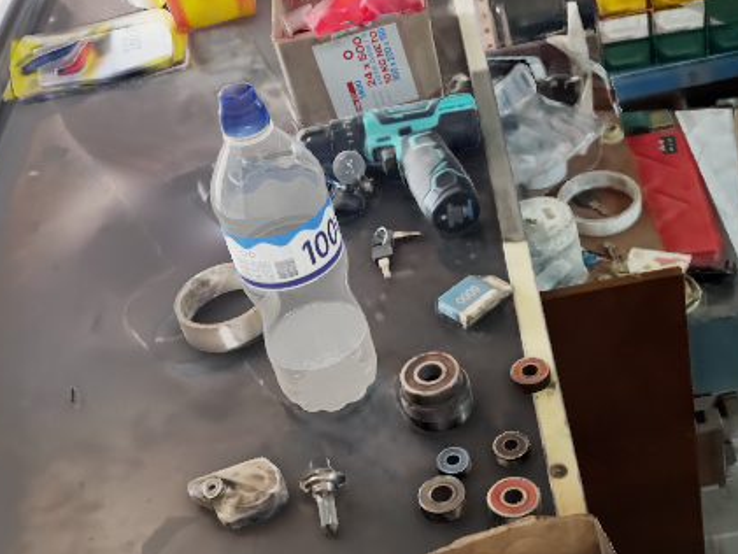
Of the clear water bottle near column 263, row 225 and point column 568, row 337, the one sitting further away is point column 568, row 337.
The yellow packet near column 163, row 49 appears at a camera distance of 149.3cm.
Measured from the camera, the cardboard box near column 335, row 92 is 125.8cm away.
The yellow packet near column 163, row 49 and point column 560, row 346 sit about 64.5cm from each other.
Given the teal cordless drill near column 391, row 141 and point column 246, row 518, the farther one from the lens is the teal cordless drill near column 391, row 141.
